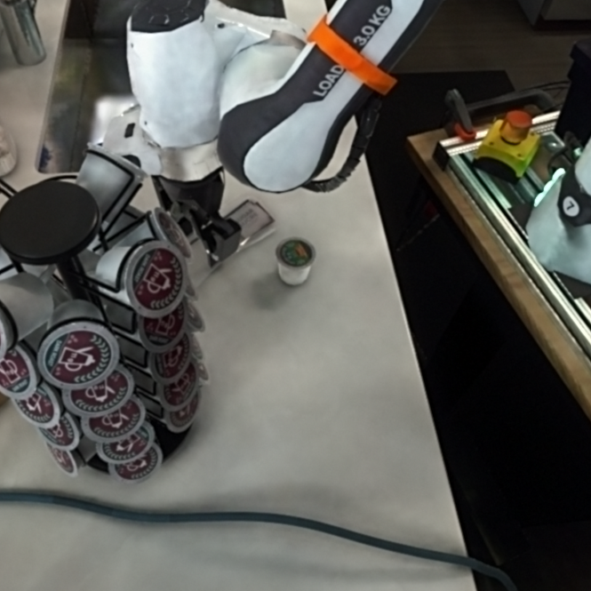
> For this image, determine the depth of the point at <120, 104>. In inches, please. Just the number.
45.7
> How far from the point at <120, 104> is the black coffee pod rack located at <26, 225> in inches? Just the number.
34.6
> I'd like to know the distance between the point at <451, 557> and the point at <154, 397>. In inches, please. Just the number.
12.7
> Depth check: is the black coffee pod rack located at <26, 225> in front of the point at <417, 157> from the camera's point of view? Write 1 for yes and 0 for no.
1
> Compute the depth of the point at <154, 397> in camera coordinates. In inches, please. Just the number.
21.0
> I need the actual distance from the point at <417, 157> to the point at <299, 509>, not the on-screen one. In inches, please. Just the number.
25.1
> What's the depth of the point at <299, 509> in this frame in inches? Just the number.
24.8
